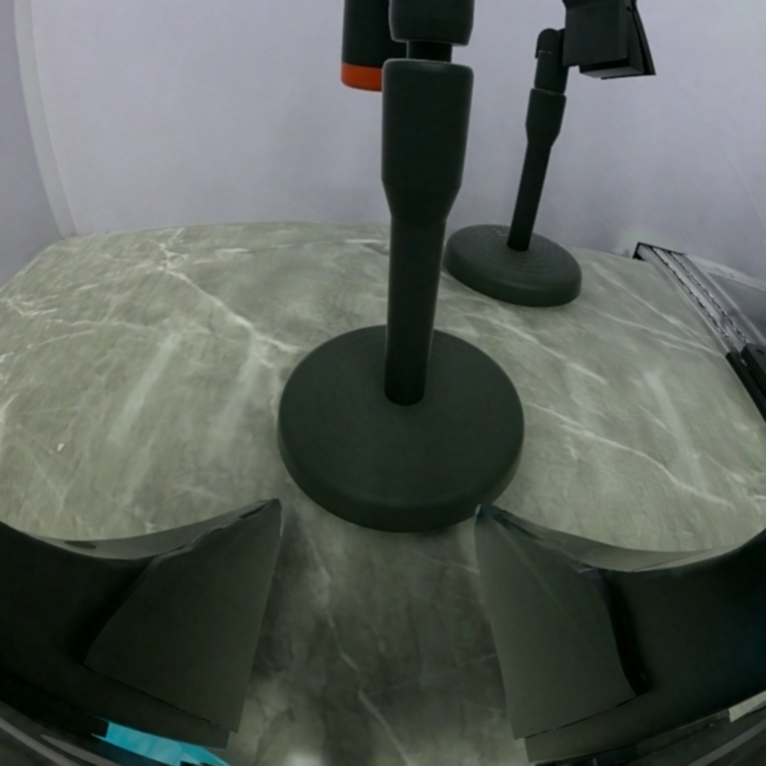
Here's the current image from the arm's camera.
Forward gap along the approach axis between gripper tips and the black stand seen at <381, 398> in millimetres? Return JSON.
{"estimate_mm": 55}

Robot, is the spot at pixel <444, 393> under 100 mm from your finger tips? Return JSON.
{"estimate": true}

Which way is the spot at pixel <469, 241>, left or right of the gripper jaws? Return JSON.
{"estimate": "right"}

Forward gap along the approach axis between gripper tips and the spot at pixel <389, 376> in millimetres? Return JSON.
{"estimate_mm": 53}

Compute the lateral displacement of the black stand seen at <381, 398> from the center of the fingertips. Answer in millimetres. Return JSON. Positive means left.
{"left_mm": -2}

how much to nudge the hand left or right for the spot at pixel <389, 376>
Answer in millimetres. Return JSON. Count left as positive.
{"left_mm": -5}

